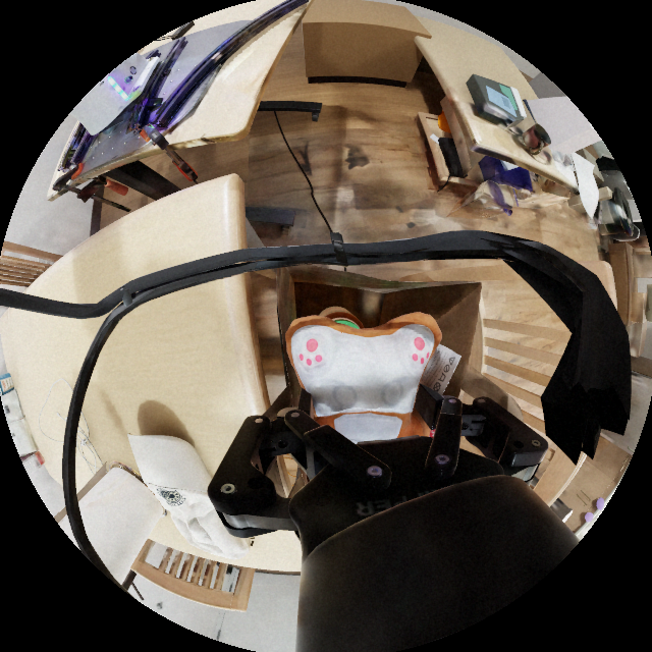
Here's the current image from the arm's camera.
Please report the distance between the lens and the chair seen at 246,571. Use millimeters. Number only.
381
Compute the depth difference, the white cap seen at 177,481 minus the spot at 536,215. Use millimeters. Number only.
-718
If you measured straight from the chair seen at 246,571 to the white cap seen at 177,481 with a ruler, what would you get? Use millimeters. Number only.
581
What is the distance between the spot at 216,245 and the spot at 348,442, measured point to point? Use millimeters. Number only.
226
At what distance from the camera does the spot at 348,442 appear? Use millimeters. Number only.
82
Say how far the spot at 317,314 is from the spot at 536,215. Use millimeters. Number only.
1606
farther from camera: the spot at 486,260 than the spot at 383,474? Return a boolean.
True
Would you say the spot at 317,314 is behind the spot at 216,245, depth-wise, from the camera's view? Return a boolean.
True
